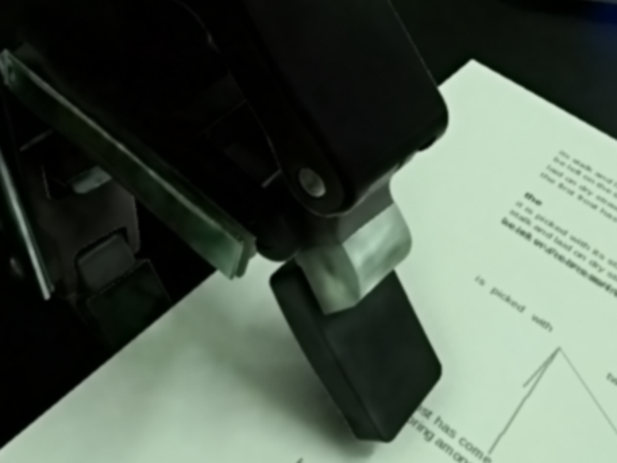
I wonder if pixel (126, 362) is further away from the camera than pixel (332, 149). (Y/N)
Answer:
Y
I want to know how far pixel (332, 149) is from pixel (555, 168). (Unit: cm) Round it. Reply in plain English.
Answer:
Just about 12 cm.
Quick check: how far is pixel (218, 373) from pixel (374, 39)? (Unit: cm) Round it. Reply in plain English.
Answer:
They're about 7 cm apart.
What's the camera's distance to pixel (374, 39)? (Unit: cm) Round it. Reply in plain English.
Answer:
Looks like 11 cm.
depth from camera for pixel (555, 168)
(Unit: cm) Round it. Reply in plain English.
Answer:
21 cm, roughly.
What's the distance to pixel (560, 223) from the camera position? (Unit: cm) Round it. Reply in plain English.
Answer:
Close to 20 cm.
